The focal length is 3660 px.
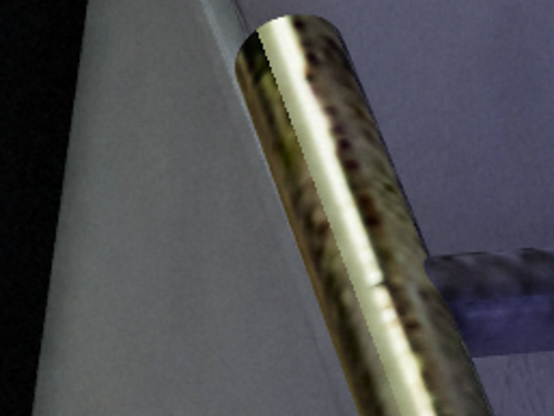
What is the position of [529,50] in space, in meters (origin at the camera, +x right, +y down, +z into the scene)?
(0.026, -0.016, 0.383)

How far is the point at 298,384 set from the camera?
0.471 metres

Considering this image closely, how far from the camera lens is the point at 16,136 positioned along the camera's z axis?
591 millimetres

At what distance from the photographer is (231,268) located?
496 millimetres

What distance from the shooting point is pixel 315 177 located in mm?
350

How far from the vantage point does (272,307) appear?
18.87 inches

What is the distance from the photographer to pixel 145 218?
21.20 inches

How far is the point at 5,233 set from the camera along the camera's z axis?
0.606m

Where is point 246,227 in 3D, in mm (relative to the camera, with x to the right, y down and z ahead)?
(-4, 3, 488)

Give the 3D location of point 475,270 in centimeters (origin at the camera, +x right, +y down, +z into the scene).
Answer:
(1.8, 0.6, 34.2)

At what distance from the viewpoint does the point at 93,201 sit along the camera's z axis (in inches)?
22.35

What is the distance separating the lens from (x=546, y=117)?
380 mm
